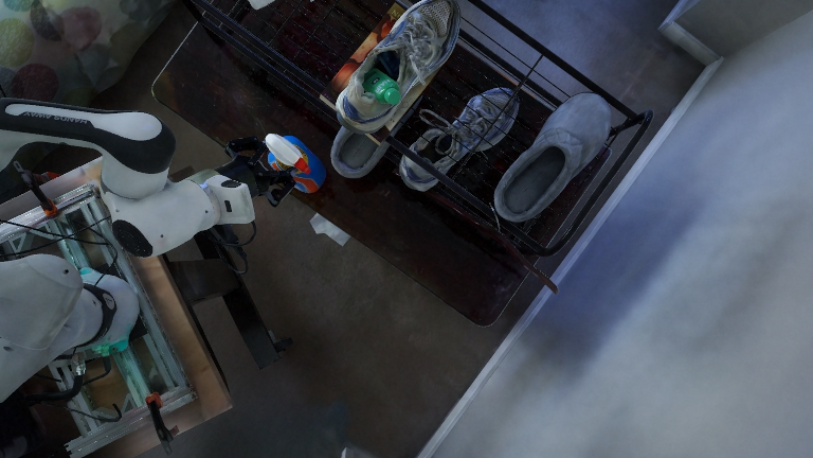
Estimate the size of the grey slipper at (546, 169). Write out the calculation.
Real size: about 25.9 cm
Opposite edges: (507, 219), (603, 97)
Size in pixels = sqrt((603 - 507)^2 + (219 - 97)^2) = 155 px
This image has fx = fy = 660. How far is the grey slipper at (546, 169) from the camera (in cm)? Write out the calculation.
Distance = focal length * real size / size in pixels = 660 * 25.9 / 155 = 110.3 cm
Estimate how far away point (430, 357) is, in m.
2.223
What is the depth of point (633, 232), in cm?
183.0
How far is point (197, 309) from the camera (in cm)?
220.6
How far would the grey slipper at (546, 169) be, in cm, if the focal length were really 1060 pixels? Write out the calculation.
Distance = focal length * real size / size in pixels = 1060 * 25.9 / 155 = 177.1 cm
